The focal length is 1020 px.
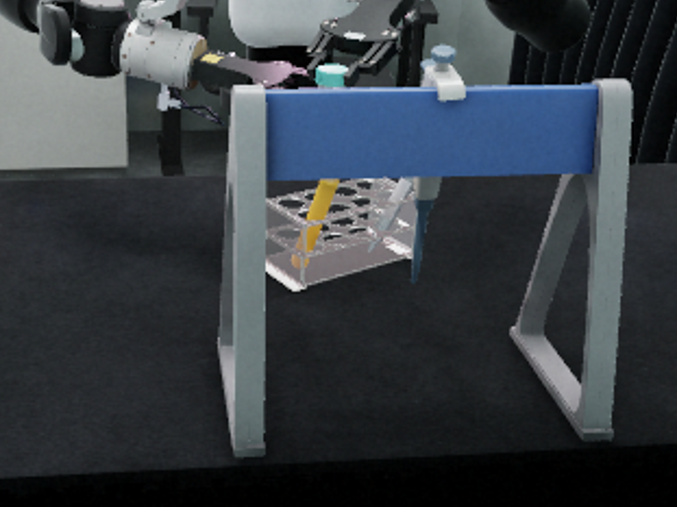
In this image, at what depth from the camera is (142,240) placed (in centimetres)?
112.6

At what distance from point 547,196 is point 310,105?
62.2 cm

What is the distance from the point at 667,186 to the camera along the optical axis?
1371 millimetres

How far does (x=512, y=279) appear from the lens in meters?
1.100

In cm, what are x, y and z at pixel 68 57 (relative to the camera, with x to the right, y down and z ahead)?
(-28.2, -20.5, 104.3)

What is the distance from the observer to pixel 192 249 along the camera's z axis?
1115 mm

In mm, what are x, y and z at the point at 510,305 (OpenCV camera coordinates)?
(169, 53, 1047)

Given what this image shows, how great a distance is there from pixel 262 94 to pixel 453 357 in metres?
0.334

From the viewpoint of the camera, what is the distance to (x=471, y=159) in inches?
31.32

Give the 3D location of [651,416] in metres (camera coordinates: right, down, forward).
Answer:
(0.258, 0.137, 0.887)

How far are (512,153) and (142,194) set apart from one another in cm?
57.8

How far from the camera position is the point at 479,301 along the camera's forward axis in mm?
1051

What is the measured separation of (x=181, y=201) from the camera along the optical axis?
48.49 inches

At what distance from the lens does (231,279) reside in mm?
871

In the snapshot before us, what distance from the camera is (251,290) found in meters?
0.765
